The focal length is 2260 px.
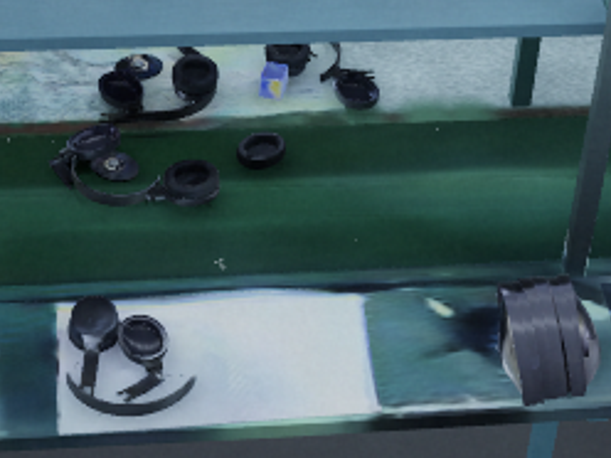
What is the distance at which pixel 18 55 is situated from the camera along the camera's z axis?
177.17 inches

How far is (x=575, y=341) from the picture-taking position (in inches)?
151.13

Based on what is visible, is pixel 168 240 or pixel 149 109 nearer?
pixel 168 240

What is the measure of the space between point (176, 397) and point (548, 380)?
2.070 feet

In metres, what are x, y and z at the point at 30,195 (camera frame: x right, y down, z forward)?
(-0.507, -0.061, 4.188)

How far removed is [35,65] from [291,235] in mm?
692

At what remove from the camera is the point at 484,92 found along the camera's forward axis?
450.0 cm

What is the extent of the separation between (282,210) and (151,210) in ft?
0.791

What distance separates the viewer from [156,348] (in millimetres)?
3887

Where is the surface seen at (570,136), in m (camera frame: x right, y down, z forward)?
(0.517, -0.181, 4.413)

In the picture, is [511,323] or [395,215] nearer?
[511,323]

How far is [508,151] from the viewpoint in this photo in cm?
436.7

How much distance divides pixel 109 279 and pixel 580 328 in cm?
83.9

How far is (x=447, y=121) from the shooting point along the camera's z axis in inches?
174.19

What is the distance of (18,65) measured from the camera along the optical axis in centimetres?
447.6

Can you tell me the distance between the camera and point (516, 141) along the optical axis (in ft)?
14.407

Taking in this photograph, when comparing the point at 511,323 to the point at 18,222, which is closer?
the point at 511,323
